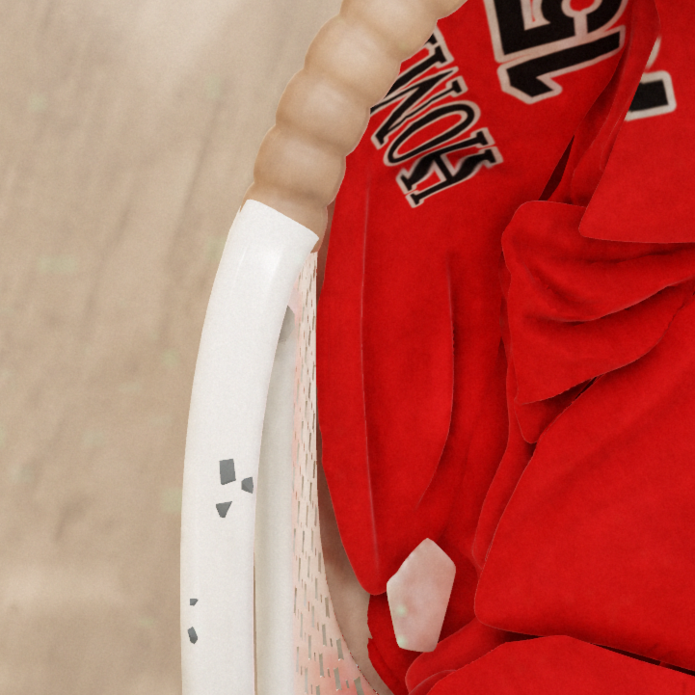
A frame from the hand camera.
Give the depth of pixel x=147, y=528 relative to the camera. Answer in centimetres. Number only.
35.1

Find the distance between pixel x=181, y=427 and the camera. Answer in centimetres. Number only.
34.5

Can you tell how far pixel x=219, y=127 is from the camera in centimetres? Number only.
32.6

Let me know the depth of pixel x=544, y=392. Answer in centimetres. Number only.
29.7

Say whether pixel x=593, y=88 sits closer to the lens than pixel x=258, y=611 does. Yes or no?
No.

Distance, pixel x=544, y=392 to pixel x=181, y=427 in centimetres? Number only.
9.2

